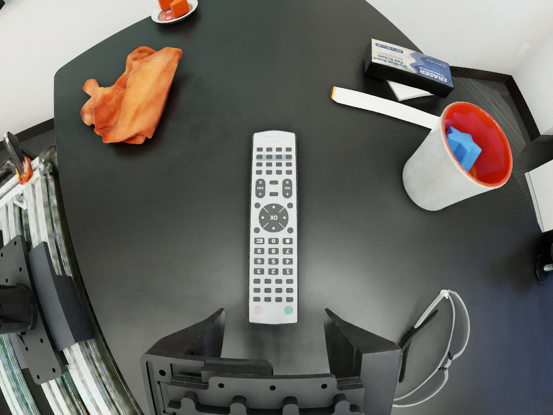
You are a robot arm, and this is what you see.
between the black clamp at (543, 274) and the clear safety glasses at (429, 388) which is further from camera the black clamp
What's the distance to the remote control at (271, 256) from the camera position? Answer in inches. 10.4 inches
I'm wondering how far the surface at (532, 24) is from the remote control at (271, 256). Answer in inches. 73.6 inches
Give me the direct distance from the white mug at (440, 170) to the eraser box at (425, 78). Answer in inches. 6.9 inches
Depth estimate for the eraser box at (425, 78), please. Answer in inches. 12.3 inches
Answer this for the image: the orange cloth at (118, 102) closer to the camera than the white mug at (440, 170)? Return a boolean. false
How far is the surface at (30, 127) beyond the surface at (415, 66) as seen from the camera? Answer in inches. 35.1 inches
Could you tell me how far apart the orange cloth at (118, 102) and the black clamp at (543, 274) really are? Answer in inches. 25.8 inches
